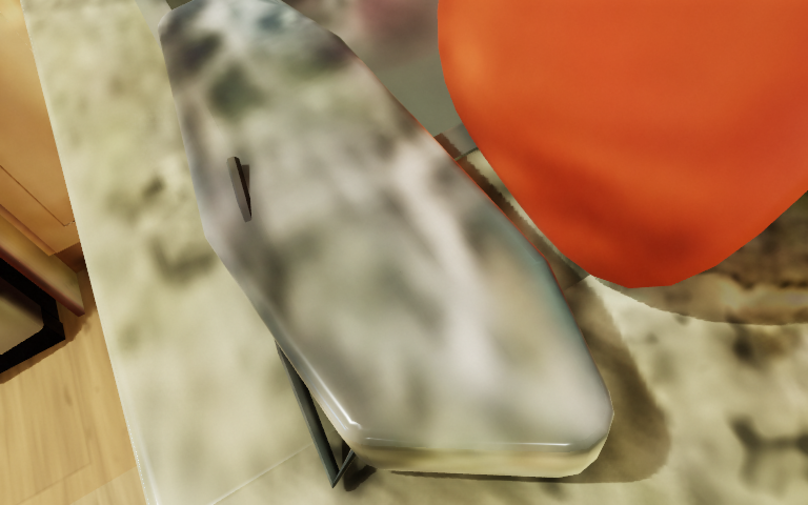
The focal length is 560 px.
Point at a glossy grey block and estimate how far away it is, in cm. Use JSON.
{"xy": [260, 107], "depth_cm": 24.1}
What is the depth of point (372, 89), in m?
0.236
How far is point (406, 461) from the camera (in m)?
0.161
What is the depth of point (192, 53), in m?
0.274
